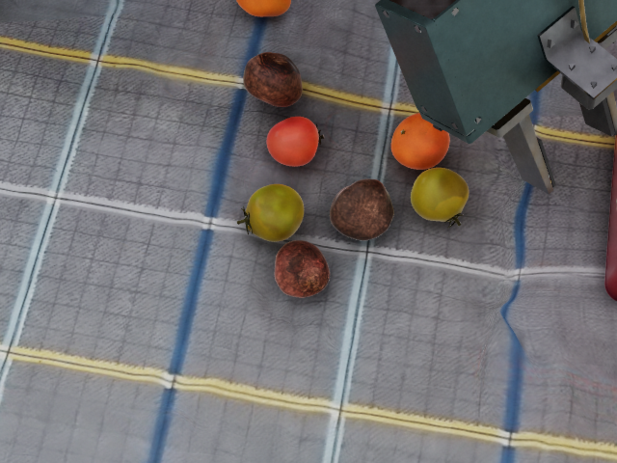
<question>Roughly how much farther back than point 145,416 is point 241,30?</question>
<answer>13 centimeters</answer>
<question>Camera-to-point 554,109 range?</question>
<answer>85 centimeters</answer>
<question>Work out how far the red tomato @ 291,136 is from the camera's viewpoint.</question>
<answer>80 centimeters</answer>
